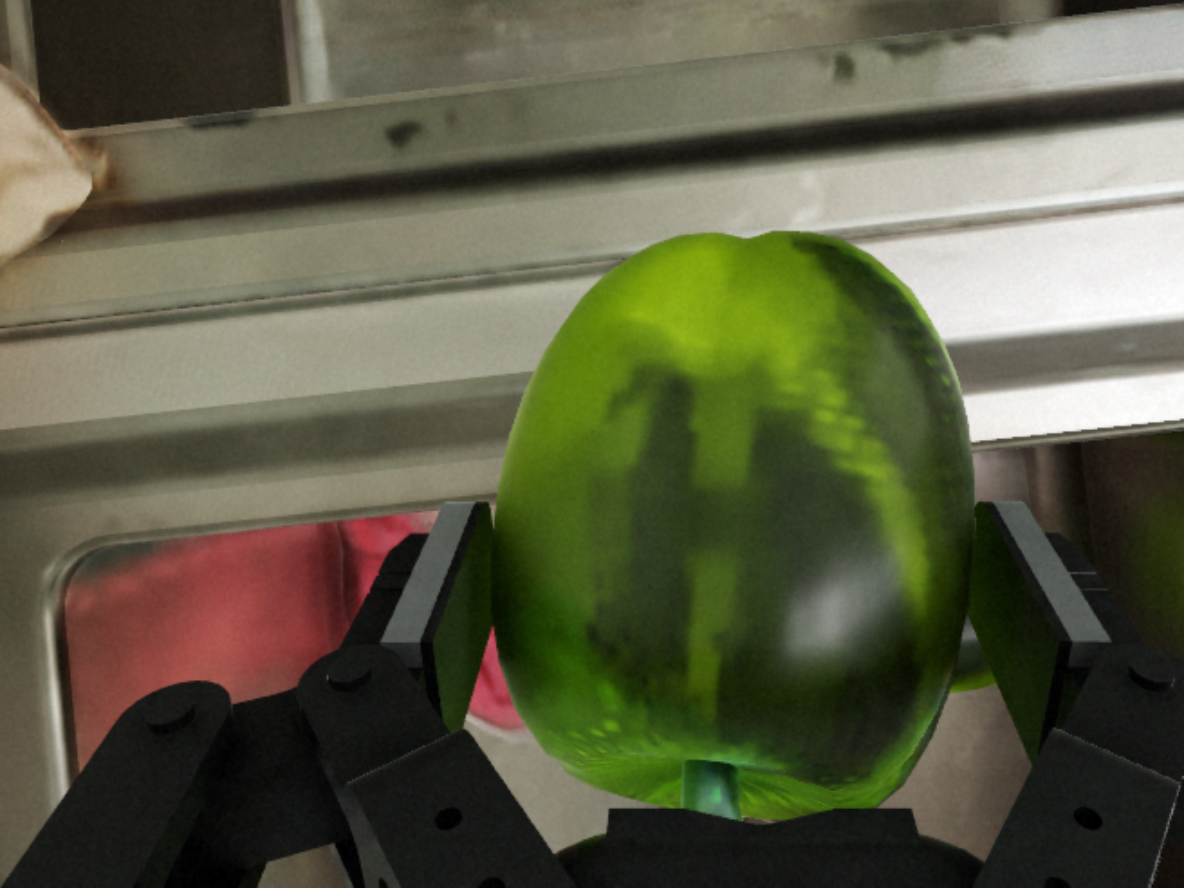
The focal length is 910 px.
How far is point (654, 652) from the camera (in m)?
0.12
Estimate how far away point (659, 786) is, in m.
0.15
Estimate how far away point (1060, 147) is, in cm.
27.7
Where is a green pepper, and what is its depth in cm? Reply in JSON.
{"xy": [675, 643], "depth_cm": 12.2}
